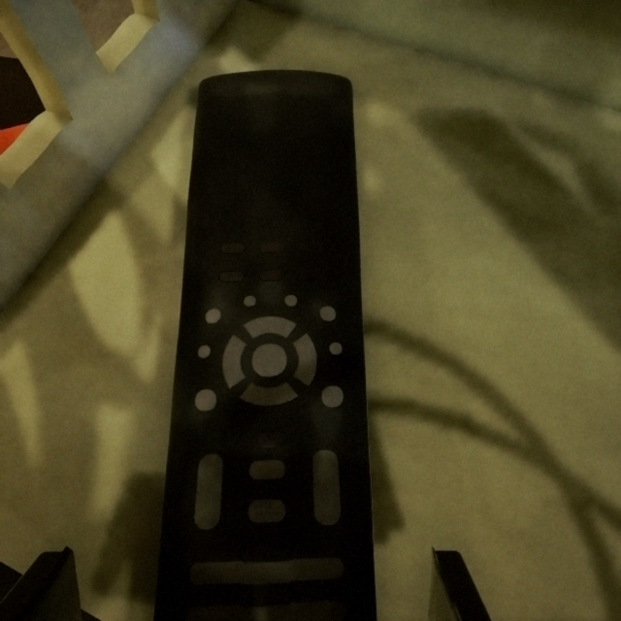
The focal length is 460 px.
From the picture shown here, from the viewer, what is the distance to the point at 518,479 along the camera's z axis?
0.477 ft

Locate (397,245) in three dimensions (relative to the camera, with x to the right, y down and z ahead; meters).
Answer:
(0.033, -0.025, 0.178)

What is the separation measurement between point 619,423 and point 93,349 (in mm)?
179

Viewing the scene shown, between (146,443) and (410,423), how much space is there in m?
0.087

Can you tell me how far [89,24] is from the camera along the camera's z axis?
0.961 m

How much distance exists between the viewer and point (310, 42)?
221 mm

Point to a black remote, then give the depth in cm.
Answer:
[248,444], 12.2 cm

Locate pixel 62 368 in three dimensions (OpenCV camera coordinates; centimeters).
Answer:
(-8.6, 2.0, 16.0)

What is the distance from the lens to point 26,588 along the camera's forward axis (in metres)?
0.097

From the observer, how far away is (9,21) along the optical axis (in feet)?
0.445

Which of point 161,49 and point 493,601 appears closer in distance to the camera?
point 493,601

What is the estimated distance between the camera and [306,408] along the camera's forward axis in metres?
0.126

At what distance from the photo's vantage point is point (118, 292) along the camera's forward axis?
171 mm

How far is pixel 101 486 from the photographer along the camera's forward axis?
0.476 feet

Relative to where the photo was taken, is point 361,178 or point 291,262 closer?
point 291,262

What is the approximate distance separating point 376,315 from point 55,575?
118 mm

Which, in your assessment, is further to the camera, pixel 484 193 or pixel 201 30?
pixel 201 30

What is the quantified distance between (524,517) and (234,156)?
15.1 centimetres
